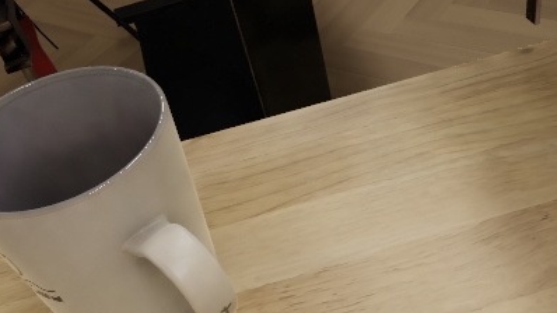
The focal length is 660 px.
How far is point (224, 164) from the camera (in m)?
0.416
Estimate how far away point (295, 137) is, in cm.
42.4
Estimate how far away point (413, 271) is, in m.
0.336
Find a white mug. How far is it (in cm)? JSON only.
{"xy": [91, 213], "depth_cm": 22.3}
